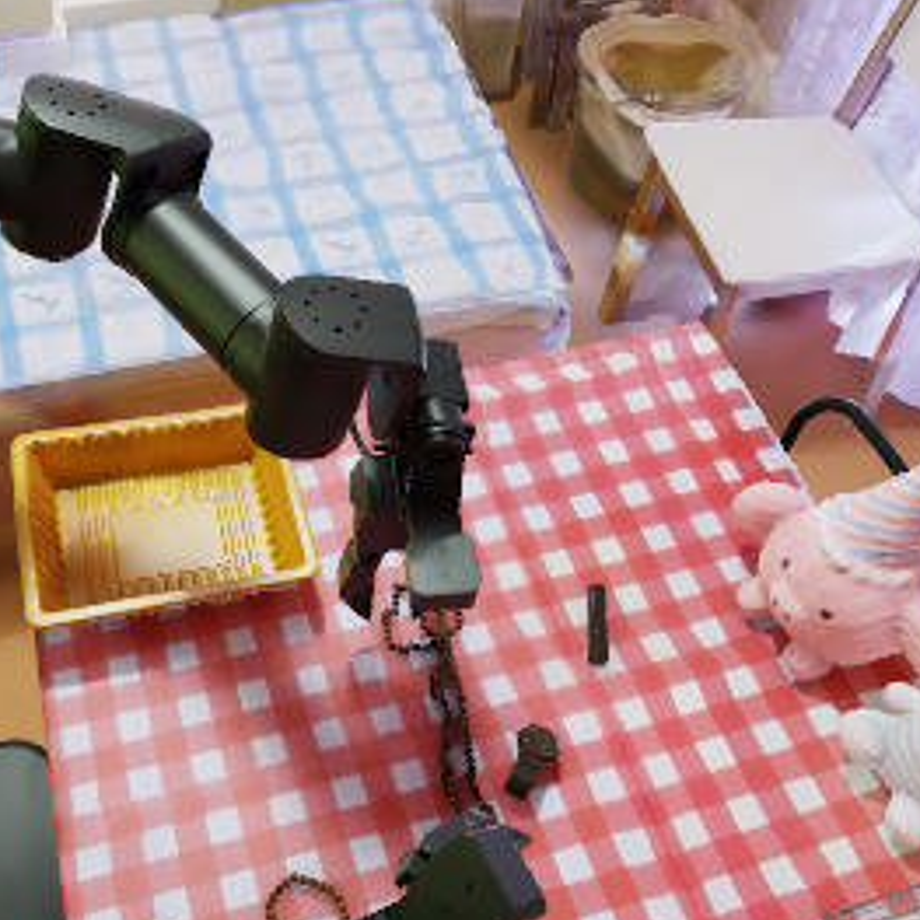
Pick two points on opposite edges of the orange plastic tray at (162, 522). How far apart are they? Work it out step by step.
Real size ≈ 25.5 cm
Edges: (18, 534), (300, 495)
Size in the image = √((300 - 18)² + (534 - 495)²) = 285 px
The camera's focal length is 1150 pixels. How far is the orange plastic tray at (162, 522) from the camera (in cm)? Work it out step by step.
Distance = focal length × real size / size in the image = 1150 × 25.5 / 285 = 102.9 cm
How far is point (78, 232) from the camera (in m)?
0.871
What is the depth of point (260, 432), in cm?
80.1
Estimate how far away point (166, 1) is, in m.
2.142
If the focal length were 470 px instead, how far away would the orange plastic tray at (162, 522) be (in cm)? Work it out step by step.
Distance = focal length × real size / size in the image = 470 × 25.5 / 285 = 42.1 cm
